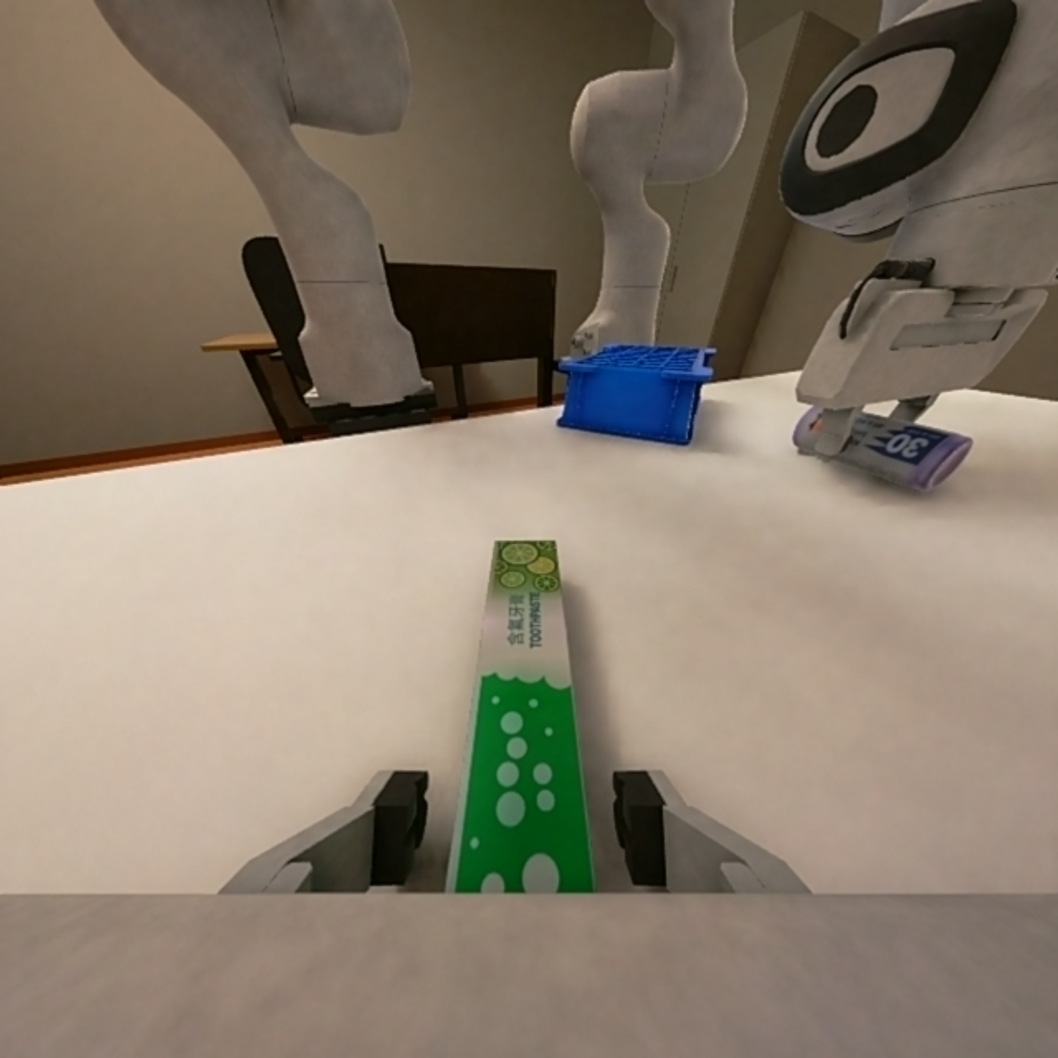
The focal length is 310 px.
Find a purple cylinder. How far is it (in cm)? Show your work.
Location: (880, 450)
Edges: (874, 474), (887, 416)
Size in the image = √((887 − 874)² + (474 − 416)²) = 59 px
Real size ≈ 5.0 cm
Distance from the camera = focal length × real size / size in the image = 310 × 5.0 / 59 = 26.3 cm
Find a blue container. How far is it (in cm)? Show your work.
Location: (660, 402)
Edges: (567, 388), (700, 397)
Size in the image = √((700 − 567)² + (397 − 388)²) = 133 px
Real size ≈ 15.0 cm
Distance from the camera = focal length × real size / size in the image = 310 × 15.0 / 133 = 35.0 cm
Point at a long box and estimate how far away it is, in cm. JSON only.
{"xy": [519, 751], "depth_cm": 9.2}
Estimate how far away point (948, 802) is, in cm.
10.3
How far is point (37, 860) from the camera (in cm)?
9.3
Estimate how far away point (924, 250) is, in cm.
21.6
